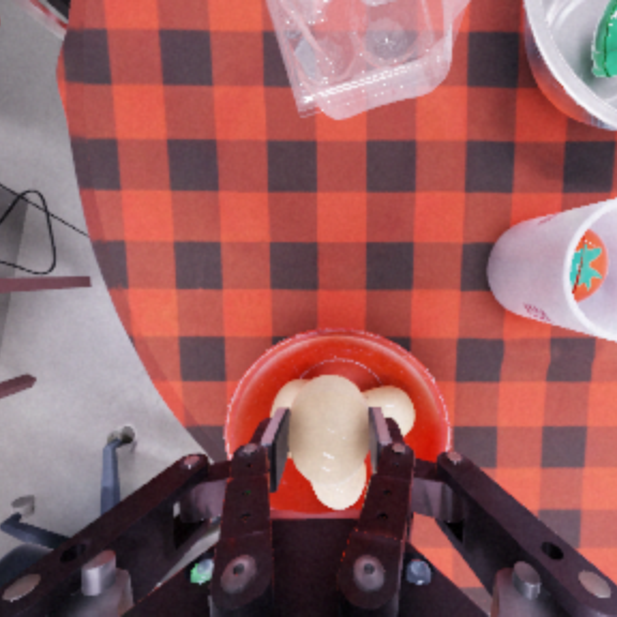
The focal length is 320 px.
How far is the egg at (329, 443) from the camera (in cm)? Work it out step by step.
Actual span ≈ 5.3 cm
Opposite edges: (329, 375), (329, 486)
Span in the image = 486 - 375 = 111 px
Depth = focal length * actual span / span in the image = 320 * 5.3 / 111 = 15.3 cm
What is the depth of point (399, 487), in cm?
9.4
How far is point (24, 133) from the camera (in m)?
0.96
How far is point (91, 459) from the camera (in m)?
1.08
